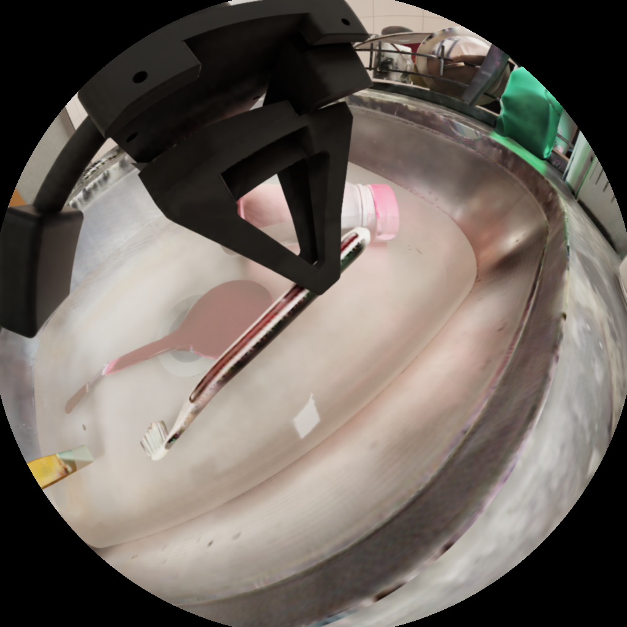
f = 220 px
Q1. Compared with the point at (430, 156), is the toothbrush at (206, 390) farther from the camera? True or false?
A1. False

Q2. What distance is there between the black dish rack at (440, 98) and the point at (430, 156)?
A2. 17.8 centimeters

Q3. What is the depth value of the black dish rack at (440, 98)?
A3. 18.1 centimeters

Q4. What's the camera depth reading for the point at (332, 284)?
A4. 10.6 centimeters

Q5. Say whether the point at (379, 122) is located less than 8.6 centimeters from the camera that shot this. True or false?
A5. False

